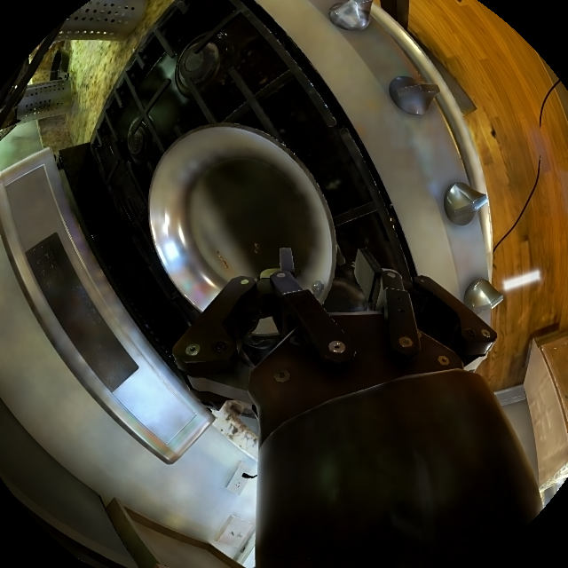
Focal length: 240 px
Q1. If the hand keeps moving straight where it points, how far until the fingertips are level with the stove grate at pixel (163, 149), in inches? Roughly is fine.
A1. About 8 in

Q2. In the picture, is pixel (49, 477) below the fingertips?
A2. Yes

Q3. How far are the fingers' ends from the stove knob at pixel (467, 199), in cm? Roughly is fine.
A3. About 17 cm

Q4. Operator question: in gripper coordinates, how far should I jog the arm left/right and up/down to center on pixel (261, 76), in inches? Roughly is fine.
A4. Left 2 in, up 7 in

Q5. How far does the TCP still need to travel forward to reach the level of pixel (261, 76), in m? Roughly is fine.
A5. About 0.17 m

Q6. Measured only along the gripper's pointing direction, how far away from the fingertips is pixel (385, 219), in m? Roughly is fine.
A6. About 0.07 m

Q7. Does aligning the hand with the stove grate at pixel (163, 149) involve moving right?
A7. No

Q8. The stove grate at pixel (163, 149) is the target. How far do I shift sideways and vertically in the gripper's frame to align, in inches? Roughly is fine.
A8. Left 8 in, up 4 in

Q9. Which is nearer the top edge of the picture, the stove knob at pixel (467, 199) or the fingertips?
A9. The stove knob at pixel (467, 199)

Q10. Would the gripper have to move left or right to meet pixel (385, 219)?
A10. Right

